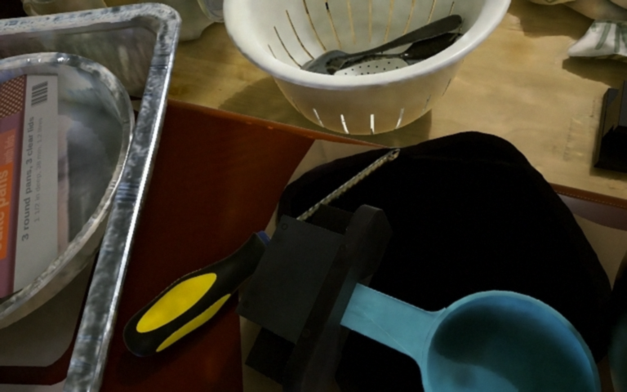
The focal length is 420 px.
Prompt: Estimate the distance between the camera and the spoon @ (327, 60). Round it.
Response: ~0.48 metres

Prompt: Estimate the distance between the camera and the screwdriver @ (197, 300). Round it.
Response: ~0.23 metres

Prompt: Estimate the distance between the camera and pixel (308, 198). Round it.
Response: ~0.27 metres

Prompt: Estimate the distance between the camera and the light blue measuring cup @ (462, 340). Round it.
Response: ~0.21 metres

Prompt: Estimate the distance between the camera and pixel (553, 373). Round it.
Response: ~0.20 metres

Prompt: Estimate the distance between the camera and pixel (102, 391). Round it.
Response: ~0.24 metres

Prompt: Can you see whether pixel (237, 31) or pixel (444, 296) is farther from the camera?
Response: pixel (237, 31)

